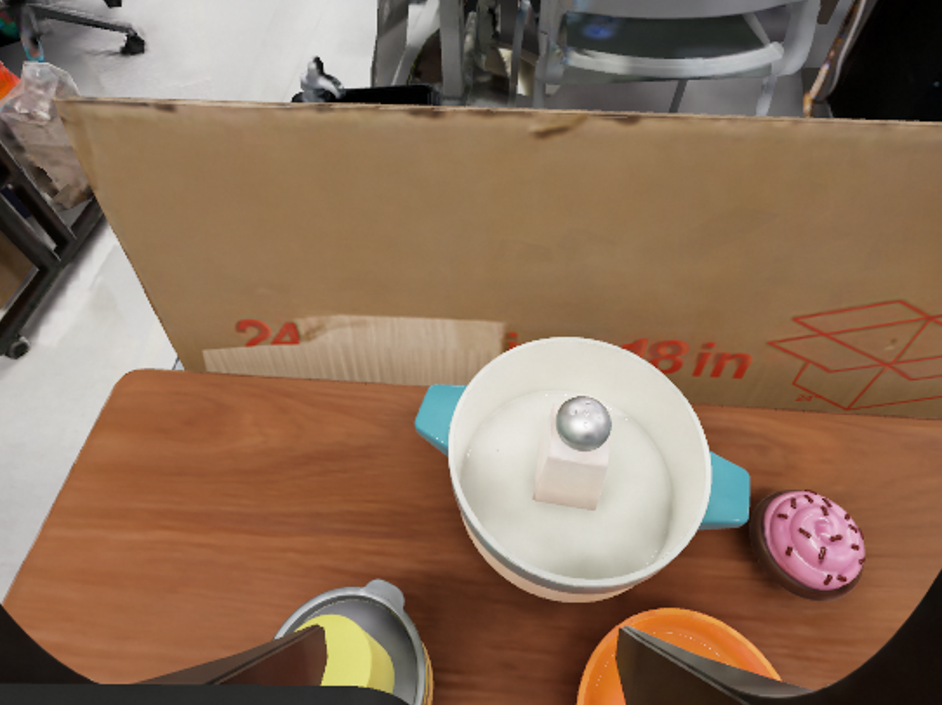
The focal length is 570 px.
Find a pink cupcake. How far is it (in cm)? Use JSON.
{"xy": [781, 527], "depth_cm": 27.0}
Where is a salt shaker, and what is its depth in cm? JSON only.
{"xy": [577, 457], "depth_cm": 27.1}
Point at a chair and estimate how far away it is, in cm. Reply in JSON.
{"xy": [673, 11], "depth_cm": 100.0}
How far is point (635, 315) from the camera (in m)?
0.349
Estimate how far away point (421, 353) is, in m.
0.387
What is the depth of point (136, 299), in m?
1.364
